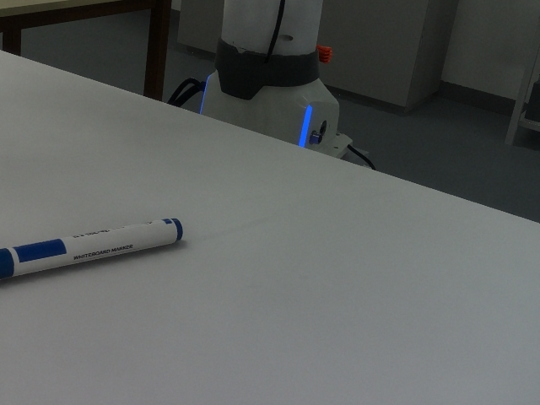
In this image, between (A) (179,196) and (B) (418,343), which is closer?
(B) (418,343)

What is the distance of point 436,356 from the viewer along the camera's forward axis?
1.448ft

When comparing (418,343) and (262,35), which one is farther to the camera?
(262,35)

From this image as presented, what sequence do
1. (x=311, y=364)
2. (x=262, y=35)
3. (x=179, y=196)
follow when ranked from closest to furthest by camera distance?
(x=311, y=364) → (x=179, y=196) → (x=262, y=35)

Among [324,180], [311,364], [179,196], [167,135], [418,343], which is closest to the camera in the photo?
[311,364]

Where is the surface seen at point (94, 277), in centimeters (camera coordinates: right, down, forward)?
(-9.8, 4.2, 46.5)

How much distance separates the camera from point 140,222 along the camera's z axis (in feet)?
1.76

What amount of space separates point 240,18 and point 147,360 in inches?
22.87

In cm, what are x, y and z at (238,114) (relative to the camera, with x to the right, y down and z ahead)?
(-3.6, -10.0, 94.3)

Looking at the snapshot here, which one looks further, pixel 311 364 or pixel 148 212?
pixel 148 212

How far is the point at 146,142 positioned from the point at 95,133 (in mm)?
42

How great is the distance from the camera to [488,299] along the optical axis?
509 millimetres

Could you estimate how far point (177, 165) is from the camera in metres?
0.64

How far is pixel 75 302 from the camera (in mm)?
438

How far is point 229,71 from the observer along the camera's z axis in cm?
93.4

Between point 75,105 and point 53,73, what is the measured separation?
94 mm

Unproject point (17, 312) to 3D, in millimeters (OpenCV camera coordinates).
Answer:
(-128, 56, 421)

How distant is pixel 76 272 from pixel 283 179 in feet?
0.72

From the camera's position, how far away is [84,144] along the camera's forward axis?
0.65 m

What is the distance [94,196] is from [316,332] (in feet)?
0.66

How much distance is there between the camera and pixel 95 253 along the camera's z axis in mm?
474

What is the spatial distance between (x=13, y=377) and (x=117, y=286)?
97mm

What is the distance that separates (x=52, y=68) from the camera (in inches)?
32.41
